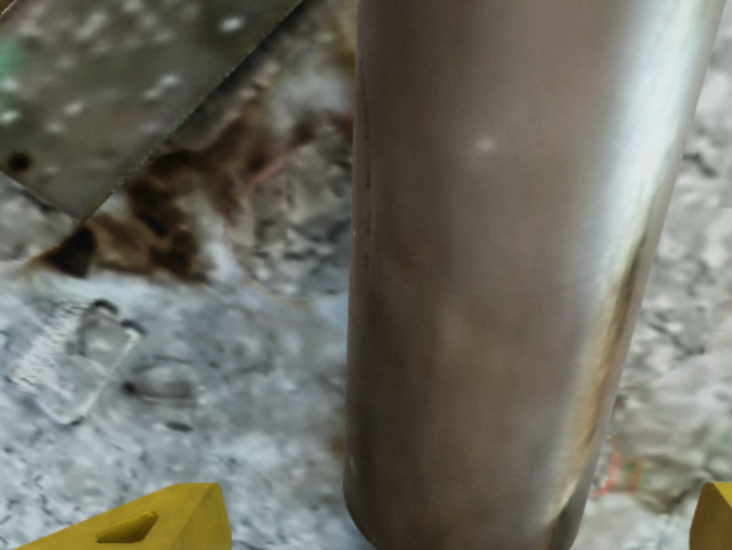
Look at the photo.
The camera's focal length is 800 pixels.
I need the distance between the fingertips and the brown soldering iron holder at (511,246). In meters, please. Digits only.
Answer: 0.038
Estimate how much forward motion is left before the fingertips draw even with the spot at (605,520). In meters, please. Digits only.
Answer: 0.050
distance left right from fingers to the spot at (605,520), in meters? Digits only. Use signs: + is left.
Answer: -0.036
